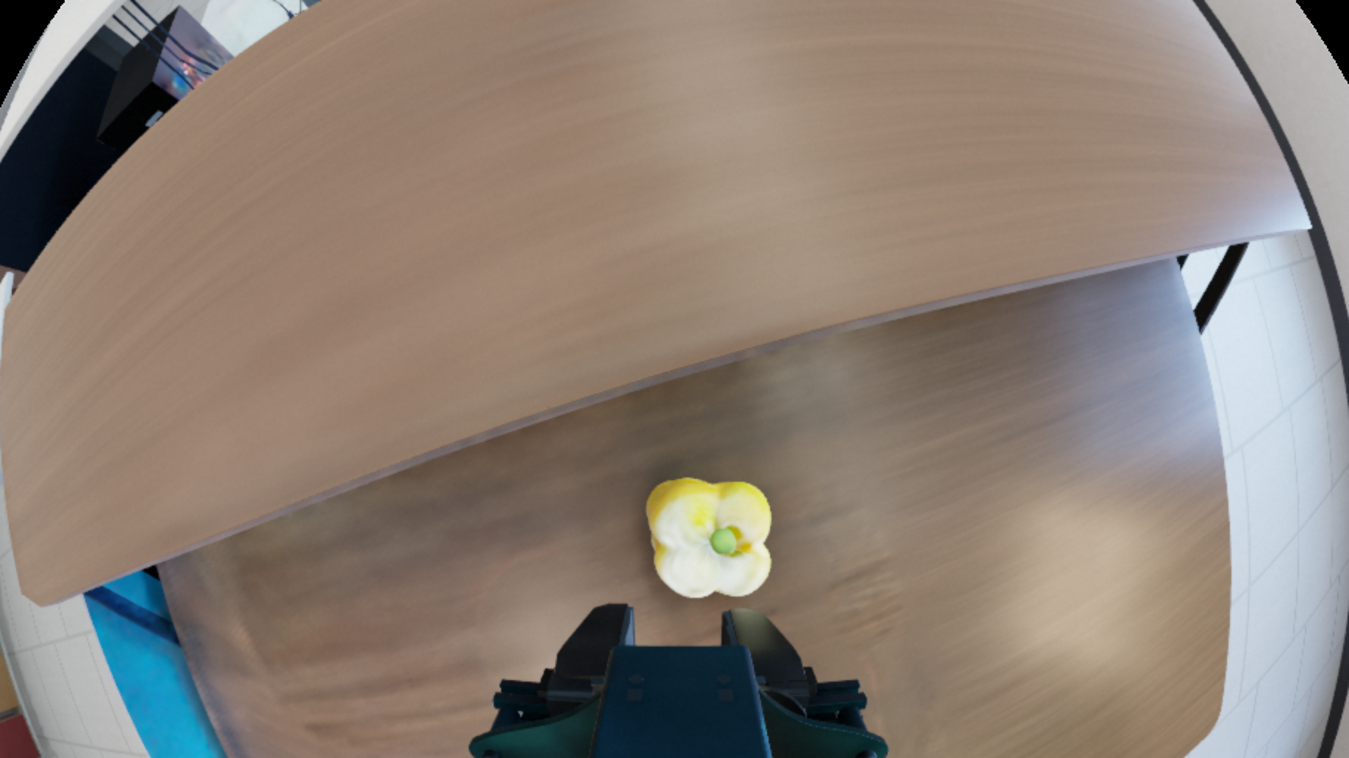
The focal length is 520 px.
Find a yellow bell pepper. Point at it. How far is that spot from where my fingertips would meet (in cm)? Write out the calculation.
Where the fingertips would meet: at (677, 631), depth ≈ 17.0 cm
Yellow bell pepper: at (686, 533), depth ≈ 20.0 cm
Forward = object depth − fingertip depth = 20.0 − 17.0 = 3.0 cm
Right of the fingertips ≈ 0.3 cm
Down from the fingertips ≈ -2.9 cm
Total distance = √(forward² + right² + down²) = √(3.0² + 0.3² + (-2.9)²) = 4.2 cm
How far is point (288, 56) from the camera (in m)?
0.120
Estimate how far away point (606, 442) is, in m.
0.247
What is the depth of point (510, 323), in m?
0.119
